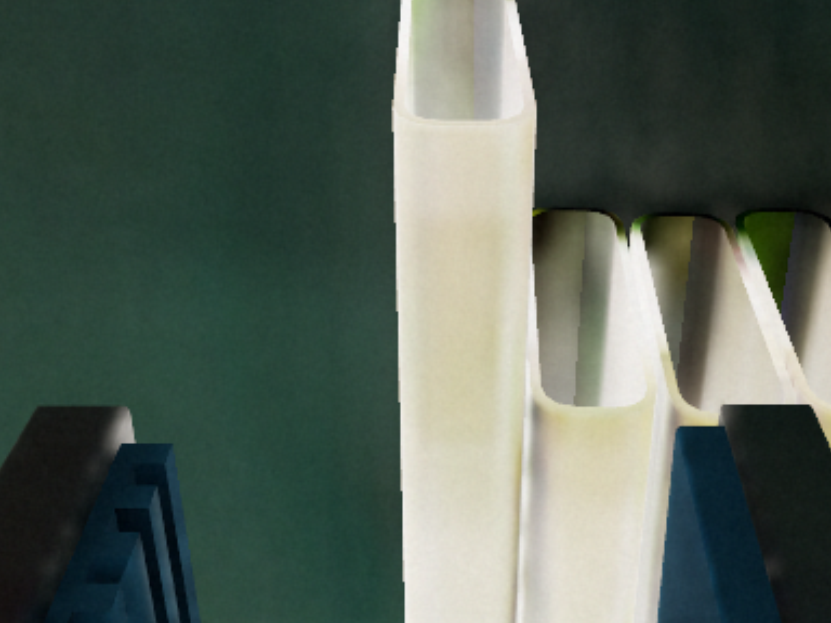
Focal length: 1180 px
(1) quick one: wrist camera frame, up or down for the fingers to point at the spot at (487, 613)
Solution: down
(2) Suppose you drive the end effector forward by 5 centimetres. Would you still come up short of the long rectangular housing near (466, 366)?
Solution: no
(3) What is the remaining forward travel for the fingers to reach the spot at (487, 613)? Roughly is fine. Say it as you would aloud.
Solution: three centimetres
(4) Would a 3.7 centimetres advance of the TCP along its approach vector fall short of the spot at (481, 338)?
Solution: no
